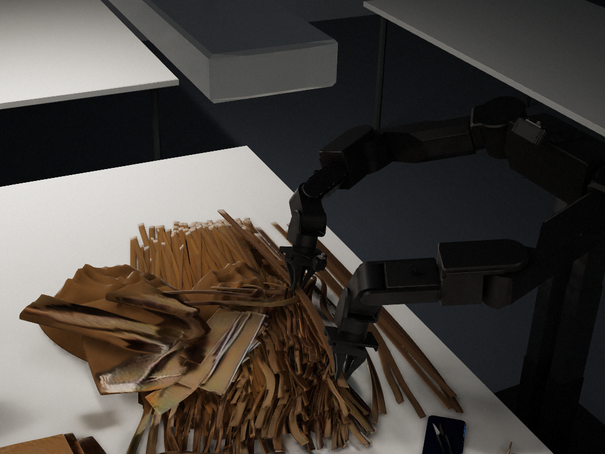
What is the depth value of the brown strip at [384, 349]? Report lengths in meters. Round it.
~2.2 m.
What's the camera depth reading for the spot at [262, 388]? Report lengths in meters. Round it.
~2.0 m.
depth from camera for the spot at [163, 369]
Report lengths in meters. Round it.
~2.0 m.
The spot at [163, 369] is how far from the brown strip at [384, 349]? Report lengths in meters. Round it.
~0.5 m.
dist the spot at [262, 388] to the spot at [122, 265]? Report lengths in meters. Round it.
~0.6 m.
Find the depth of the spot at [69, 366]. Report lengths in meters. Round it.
~2.1 m.
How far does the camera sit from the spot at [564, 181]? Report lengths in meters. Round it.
~2.0 m.
